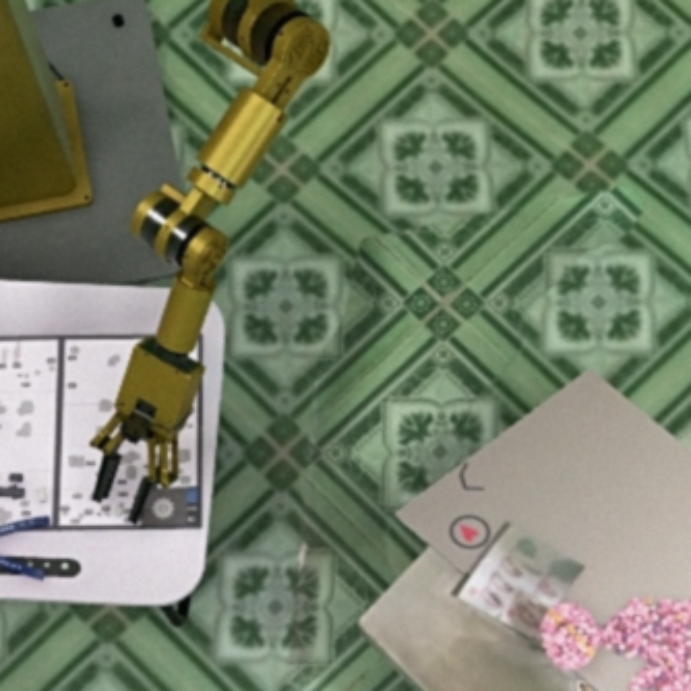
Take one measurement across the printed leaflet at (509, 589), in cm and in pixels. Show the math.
True span ≈ 12.0 cm
Edges: (489, 618), (544, 544)
Span in the image = √((544 - 489)² + (618 - 544)²) = 92 px
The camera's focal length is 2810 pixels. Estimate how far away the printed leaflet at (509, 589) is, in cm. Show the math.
Depth = focal length × true span / span in the image = 2810 × 12.0 / 92 = 366.5 cm
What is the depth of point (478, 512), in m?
3.60
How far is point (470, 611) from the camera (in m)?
3.58
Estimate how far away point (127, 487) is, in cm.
358.0
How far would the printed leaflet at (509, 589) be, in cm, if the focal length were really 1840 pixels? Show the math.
Depth = focal length × true span / span in the image = 1840 × 12.0 / 92 = 240.0 cm
